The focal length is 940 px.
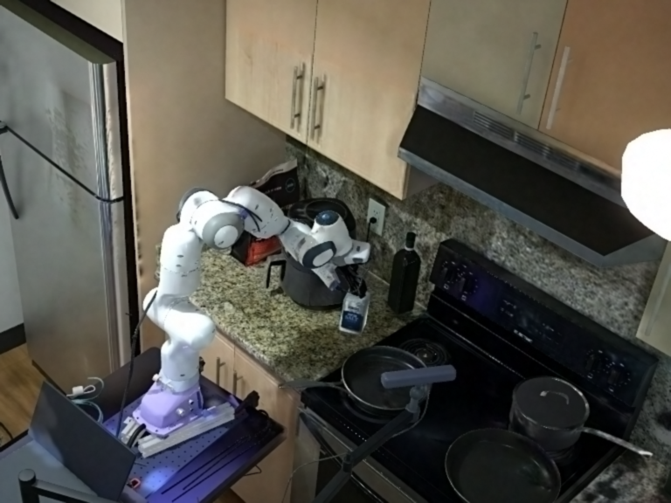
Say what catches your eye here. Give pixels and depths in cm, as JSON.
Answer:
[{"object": "small white container", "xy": [351, 310], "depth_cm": 303.7}, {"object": "cabinet door", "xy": [274, 32], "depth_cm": 287.1}, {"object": "dark bottle", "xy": [403, 258], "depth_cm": 311.8}]

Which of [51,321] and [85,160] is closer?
[85,160]

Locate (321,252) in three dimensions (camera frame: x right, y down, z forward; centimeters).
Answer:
(-4.3, 0.4, 277.1)

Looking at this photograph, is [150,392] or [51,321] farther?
[51,321]

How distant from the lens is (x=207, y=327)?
2.605 meters

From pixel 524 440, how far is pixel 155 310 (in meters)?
1.109

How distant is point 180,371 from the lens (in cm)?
272.9

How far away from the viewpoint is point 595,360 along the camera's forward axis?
2.678 m

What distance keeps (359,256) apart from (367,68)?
571mm

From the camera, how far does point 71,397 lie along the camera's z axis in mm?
3923

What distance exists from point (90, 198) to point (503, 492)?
162.9 centimetres

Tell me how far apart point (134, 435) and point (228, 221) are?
0.732 meters

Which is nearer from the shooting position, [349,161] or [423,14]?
[423,14]

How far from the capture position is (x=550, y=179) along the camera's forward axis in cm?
228.4

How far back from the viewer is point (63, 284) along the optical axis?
3.552 meters

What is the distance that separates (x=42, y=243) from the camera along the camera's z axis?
3558mm

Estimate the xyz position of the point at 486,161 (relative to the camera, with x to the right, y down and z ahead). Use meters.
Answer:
(0.379, -0.225, 2.362)

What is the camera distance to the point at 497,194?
2.286 m
